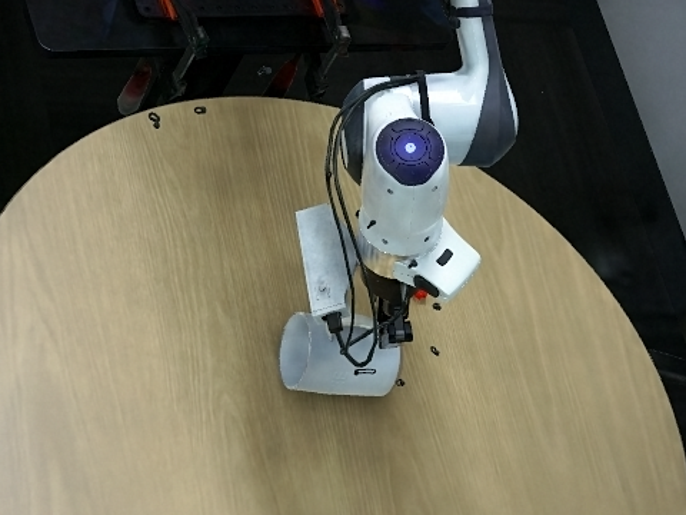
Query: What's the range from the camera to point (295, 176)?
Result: 2.54 metres.
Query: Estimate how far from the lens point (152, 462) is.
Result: 2.23 metres.
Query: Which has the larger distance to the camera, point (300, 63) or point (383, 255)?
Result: Point (300, 63).
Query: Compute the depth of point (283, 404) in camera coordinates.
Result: 2.34 metres.
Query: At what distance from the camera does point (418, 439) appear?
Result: 2.39 metres.
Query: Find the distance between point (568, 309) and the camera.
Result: 2.59 metres.
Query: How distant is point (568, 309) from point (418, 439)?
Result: 0.32 metres.
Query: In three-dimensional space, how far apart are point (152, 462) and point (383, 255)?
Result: 0.36 metres.
